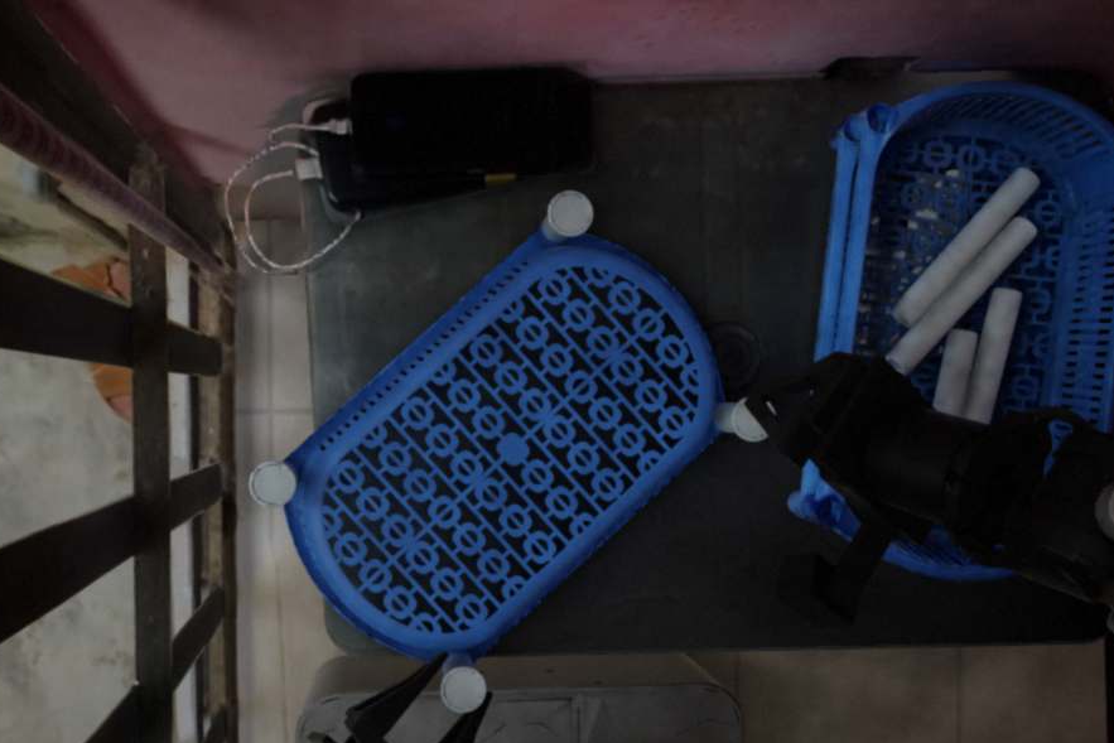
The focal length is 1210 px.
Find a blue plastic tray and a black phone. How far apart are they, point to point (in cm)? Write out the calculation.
Blue plastic tray: pixel (540, 252), depth ≈ 86.8 cm
Black phone: pixel (495, 141), depth ≈ 87.1 cm
Difference in the image plane ≈ 8.7 cm
Depth difference = 87.1 - 86.8 = 0.3 cm
Distance = √(difference in the image plane² + depth difference²) = √(8.7² + 0.3²) = 8.7 cm
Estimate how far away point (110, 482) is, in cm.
163.7
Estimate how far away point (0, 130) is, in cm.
49.3
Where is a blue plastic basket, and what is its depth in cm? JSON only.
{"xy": [1080, 198], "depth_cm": 88.4}
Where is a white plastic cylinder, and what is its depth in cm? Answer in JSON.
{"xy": [454, 690], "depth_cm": 81.0}
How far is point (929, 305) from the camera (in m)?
0.87
